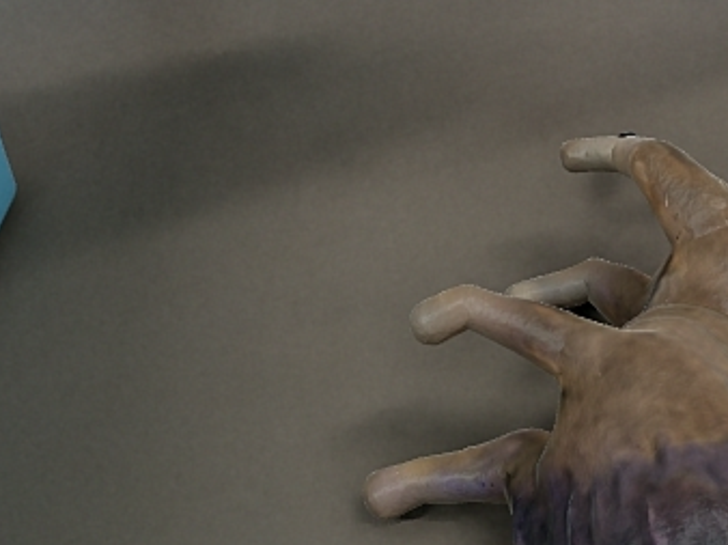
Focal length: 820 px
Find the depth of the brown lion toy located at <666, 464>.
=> 3.7 inches.
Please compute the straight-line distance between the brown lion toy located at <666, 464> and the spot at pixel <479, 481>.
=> 1.5 inches.
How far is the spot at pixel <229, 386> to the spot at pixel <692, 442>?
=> 3.8 inches.
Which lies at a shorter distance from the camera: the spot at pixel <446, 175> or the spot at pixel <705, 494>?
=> The spot at pixel <705, 494>.
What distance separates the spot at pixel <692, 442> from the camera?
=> 3.8 inches.
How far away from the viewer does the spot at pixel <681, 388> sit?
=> 4.0 inches.
